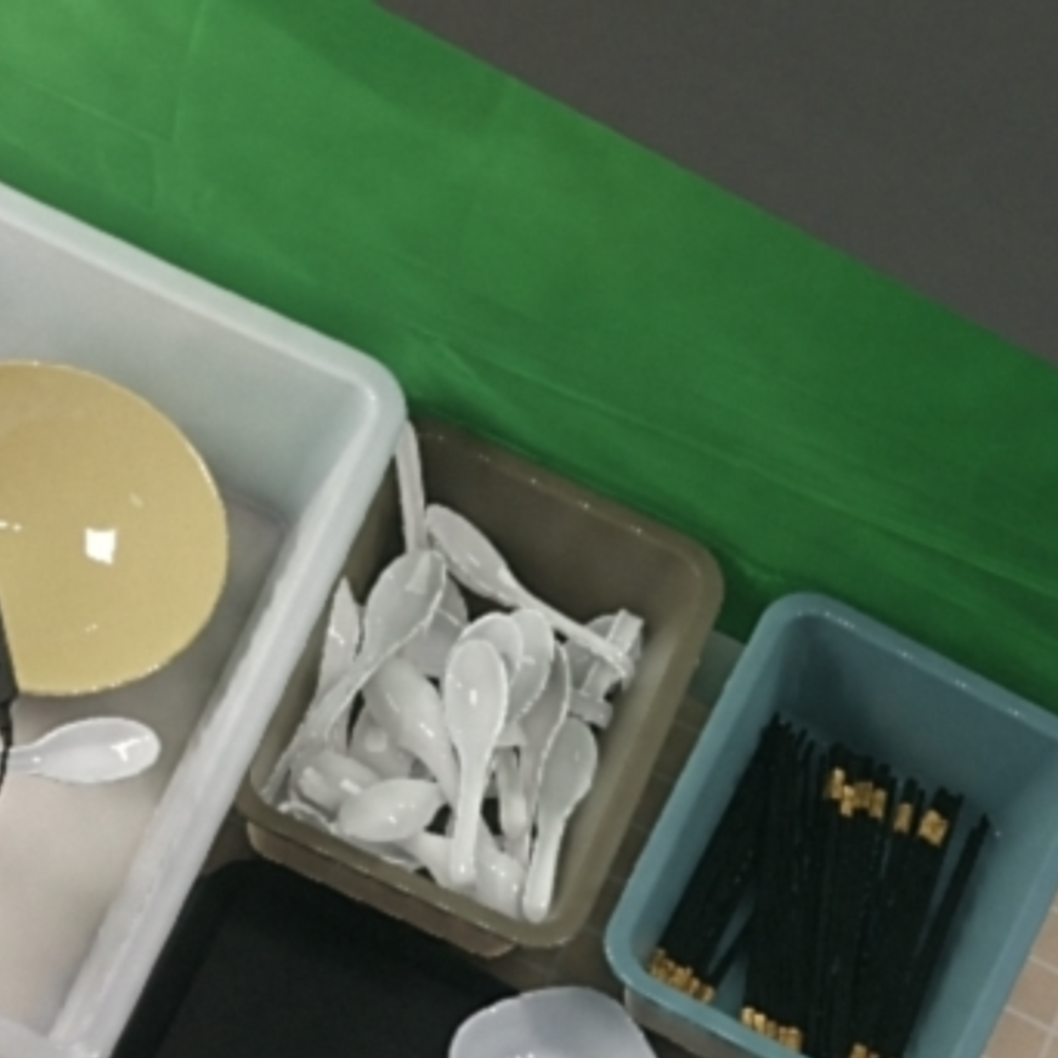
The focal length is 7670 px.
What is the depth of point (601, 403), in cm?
446.3
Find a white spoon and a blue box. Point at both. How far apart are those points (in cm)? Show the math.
White spoon: at (109, 756), depth ≈ 432.1 cm
Blue box: at (1022, 744), depth ≈ 456.4 cm
Offset across the image ≈ 51.3 cm
Depth offset = 456.4 - 432.1 = 24.3 cm
Distance = √(offset across the image² + depth offset²) = √(51.3² + 24.3²) = 56.8 cm
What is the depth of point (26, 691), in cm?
435.2
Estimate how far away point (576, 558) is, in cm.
455.0
